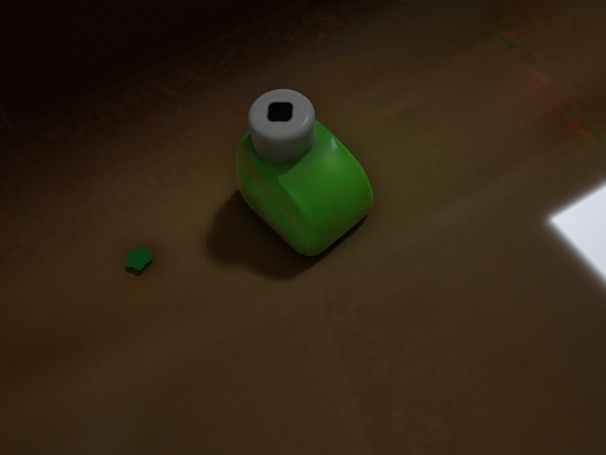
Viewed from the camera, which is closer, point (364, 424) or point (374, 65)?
point (364, 424)

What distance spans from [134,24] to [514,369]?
0.470ft

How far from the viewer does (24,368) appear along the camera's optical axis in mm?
147

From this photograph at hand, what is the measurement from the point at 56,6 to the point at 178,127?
1.92 inches

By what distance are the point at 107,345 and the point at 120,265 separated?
0.021m

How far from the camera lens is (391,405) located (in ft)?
0.446

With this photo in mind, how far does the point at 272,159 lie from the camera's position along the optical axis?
0.143m

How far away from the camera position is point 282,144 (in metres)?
0.137

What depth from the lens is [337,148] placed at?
0.476ft

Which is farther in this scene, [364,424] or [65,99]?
[65,99]

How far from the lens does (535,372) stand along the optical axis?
0.450ft

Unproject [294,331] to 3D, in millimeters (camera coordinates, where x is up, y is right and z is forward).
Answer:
(-25, -2, 146)

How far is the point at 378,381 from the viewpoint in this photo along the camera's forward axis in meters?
0.139

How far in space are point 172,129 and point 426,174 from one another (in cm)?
7.4

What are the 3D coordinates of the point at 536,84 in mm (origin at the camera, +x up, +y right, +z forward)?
(41, 68, 177)

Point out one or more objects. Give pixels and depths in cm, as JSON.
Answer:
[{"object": "green craft punch", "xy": [326, 175], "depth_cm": 14.3}]

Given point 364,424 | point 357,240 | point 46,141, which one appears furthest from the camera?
point 46,141

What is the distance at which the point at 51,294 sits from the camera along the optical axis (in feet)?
0.512
